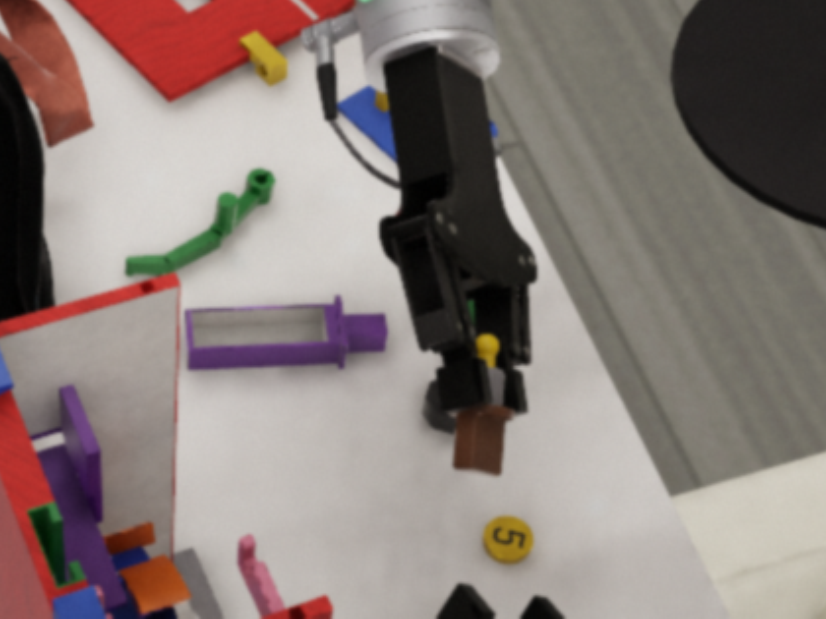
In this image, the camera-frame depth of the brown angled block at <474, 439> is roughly 77.2 cm.
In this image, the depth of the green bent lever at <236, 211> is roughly 103.7 cm.
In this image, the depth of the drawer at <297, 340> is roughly 99.9 cm.
